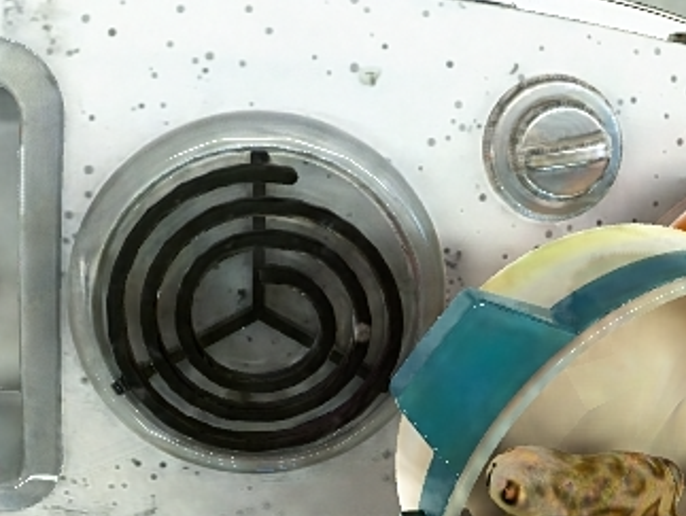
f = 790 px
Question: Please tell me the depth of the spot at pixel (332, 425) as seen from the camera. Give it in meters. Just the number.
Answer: 0.276

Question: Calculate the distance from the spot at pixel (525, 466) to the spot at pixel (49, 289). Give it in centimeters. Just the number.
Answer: 17.4

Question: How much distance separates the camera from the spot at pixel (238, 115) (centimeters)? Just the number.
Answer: 25.5

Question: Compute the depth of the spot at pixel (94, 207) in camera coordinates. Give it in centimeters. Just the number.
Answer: 25.5

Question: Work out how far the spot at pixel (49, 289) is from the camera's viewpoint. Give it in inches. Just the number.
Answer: 10.5

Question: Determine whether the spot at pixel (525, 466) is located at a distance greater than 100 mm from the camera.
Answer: Yes

